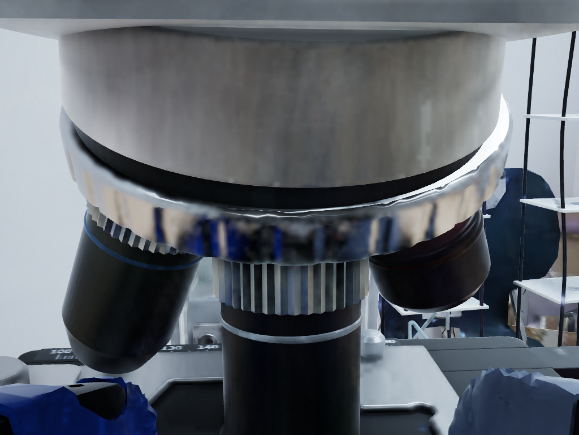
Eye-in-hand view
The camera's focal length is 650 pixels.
<question>is the surface at 72,305 more right than the gripper fingers</question>
<answer>no</answer>
<question>In the eye-in-hand camera, how far vertically is the surface at 177,417 from the gripper's approach line in metres? Round it.</question>
<answer>0.02 down</answer>
<question>does the gripper's pointing line pass within 0.05 m of the surface at 432,396</question>
<answer>yes</answer>
<question>Using the camera on my hand, how far up or down is the surface at 72,305 from where I point in metres? Round it.</question>
<answer>0.01 up</answer>
<question>How far must the arm move sideways so the gripper is aligned with the surface at 177,417 in metres? Round it.</question>
<answer>0.03 left</answer>
<question>What's the distance from my viewpoint to the surface at 432,396 in metres? Round it. Digits only.</question>
<answer>0.15</answer>
